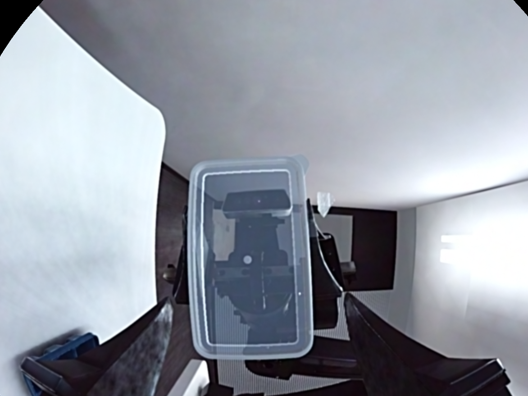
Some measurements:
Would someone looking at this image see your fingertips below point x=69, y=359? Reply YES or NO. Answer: NO
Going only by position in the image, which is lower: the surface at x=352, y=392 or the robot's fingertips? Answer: the surface at x=352, y=392
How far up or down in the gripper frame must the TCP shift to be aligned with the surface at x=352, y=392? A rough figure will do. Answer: down by 32 cm
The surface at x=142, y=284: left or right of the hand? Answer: left
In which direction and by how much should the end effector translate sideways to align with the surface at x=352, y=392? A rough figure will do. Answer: right by 14 cm
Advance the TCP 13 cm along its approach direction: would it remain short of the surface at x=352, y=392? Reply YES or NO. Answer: NO
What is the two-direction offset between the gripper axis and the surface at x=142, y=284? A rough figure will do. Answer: left by 22 cm, down by 16 cm
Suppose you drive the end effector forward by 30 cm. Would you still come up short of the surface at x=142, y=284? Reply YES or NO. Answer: NO
